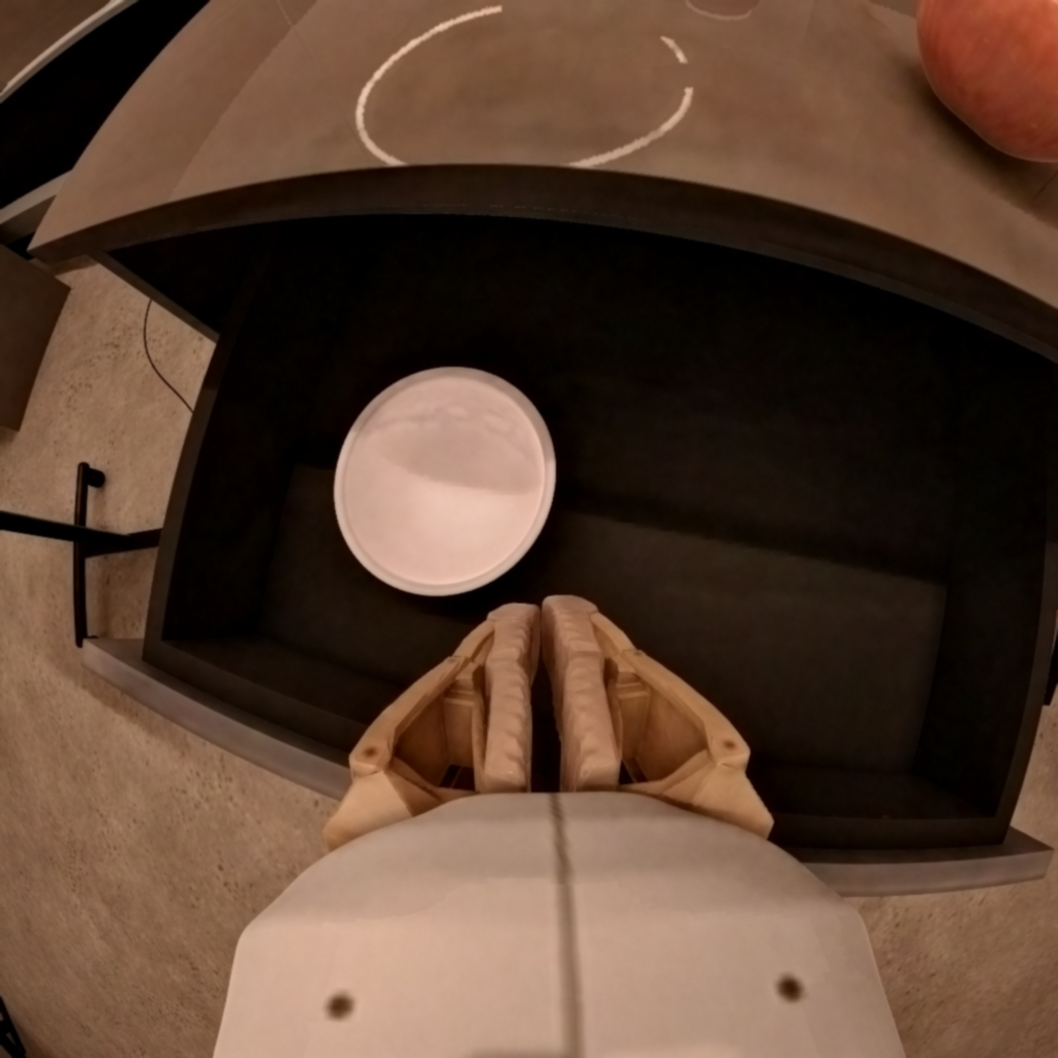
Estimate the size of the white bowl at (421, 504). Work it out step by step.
Actual size ≈ 12.7 cm
Edges: (392, 586), (497, 376)
Apparent size = sqrt((497 - 392)^2 + (586 - 376)^2) = 235 px
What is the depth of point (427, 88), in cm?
12.1
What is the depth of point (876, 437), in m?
0.31
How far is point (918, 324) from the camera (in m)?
0.32
